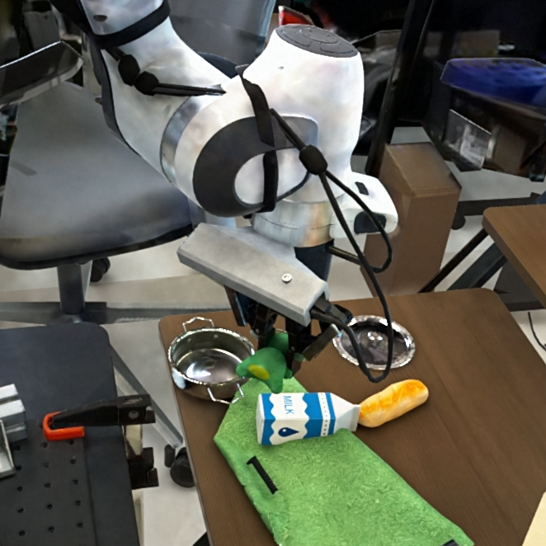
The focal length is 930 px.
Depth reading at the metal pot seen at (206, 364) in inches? 41.9 in
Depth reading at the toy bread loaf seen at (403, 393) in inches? 40.3 in
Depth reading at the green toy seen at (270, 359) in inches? 36.2 in
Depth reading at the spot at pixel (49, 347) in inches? 40.6 in
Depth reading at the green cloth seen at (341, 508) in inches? 35.8 in
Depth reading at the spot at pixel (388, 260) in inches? 30.5 in
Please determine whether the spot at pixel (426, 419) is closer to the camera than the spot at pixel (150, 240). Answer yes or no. yes
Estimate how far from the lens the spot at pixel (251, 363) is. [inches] 36.4 in
